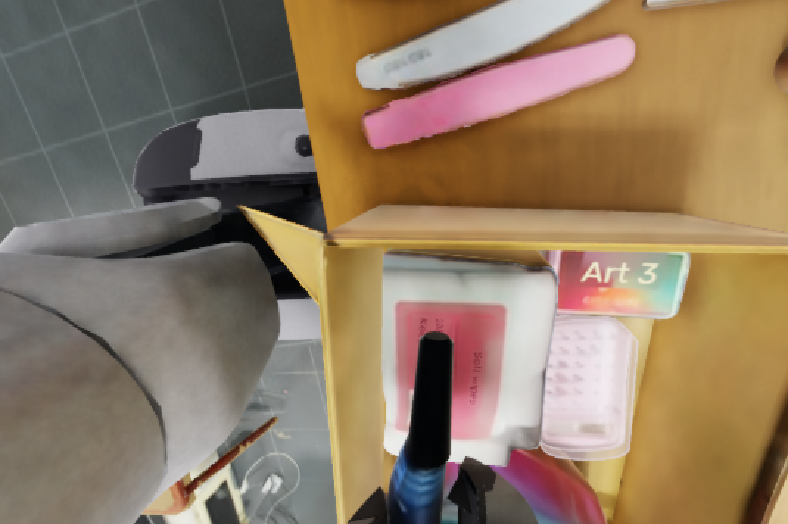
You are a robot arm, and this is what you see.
[request] Required end-effector translation to the grey nail file at pixel (482,39)? Use mm. Use a full sentence.
[reply] To land the fingertips on the grey nail file at pixel (482,39), translate the gripper 40 millimeters right, 261 millimeters up and 20 millimeters forward.
[request] how far ahead of the gripper tips is the pink nail file at pixel (432,106) along its axis
Use mm. Use a full sentence.
[reply] In the pointing direction, the distance still to close between the jaws and the pink nail file at pixel (432,106) is 39 millimeters.
[request] For the gripper to line up with the pink nail file at pixel (432,106), what vertical move in the end effector's frame is needed? Use mm. Use a full sentence.
[reply] The up/down offset of the pink nail file at pixel (432,106) from the tool axis, in the gripper's own frame, is 226 millimeters up.
